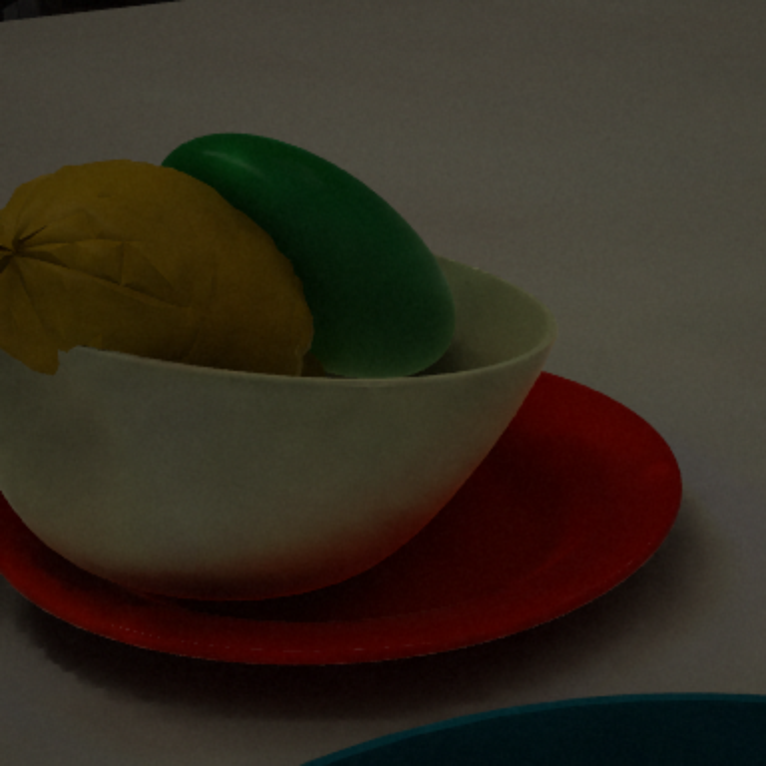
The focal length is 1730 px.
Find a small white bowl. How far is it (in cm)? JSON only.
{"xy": [380, 457], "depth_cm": 19.8}
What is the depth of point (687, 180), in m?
0.441
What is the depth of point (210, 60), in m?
0.609
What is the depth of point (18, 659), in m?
0.221
